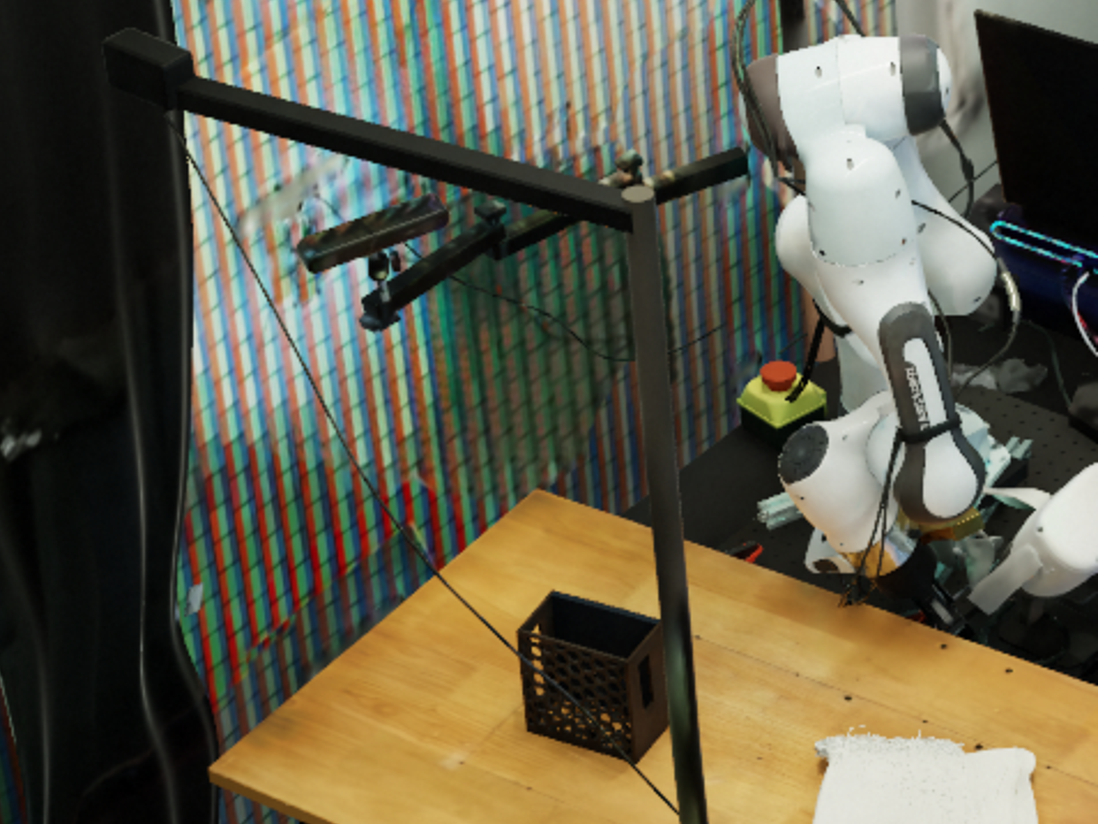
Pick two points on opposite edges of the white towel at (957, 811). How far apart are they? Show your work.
True span ≈ 22.1 cm
Endpoints: (817, 804), (1038, 815)
Apparent span = √((1038 − 817)² + (815 − 804)²) = 221 px
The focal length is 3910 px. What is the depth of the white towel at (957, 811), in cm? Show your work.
Distance = focal length × true span / apparent span = 3910 × 22.1 / 221 = 391.0 cm
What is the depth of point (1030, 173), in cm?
487.6
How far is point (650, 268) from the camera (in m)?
3.391
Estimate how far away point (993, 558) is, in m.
4.271
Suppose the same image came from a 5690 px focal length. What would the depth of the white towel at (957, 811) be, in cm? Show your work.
Distance = focal length × true span / apparent span = 5690 × 22.1 / 221 = 569.0 cm
